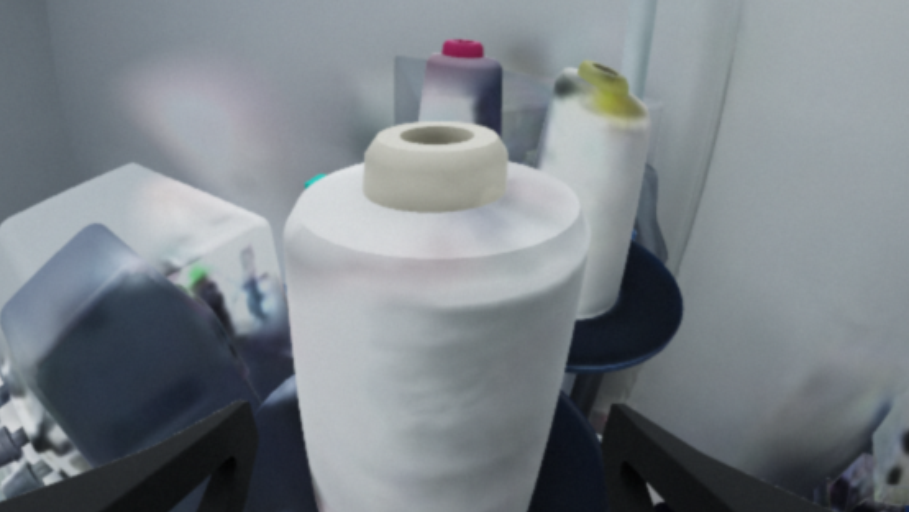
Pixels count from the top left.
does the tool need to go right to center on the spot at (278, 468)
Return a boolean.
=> False
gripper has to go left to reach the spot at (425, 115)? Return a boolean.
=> True
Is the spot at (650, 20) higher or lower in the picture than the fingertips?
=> Higher
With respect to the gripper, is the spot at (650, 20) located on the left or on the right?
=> Right
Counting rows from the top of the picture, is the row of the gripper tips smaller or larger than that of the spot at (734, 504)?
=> Smaller
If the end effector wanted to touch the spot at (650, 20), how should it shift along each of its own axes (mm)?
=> Right: 127mm, then up: 114mm, then forward: 201mm
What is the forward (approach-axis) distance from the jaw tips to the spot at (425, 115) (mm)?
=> 261mm
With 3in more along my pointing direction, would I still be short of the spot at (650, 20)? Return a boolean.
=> True
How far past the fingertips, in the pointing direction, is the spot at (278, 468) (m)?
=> 0.025m
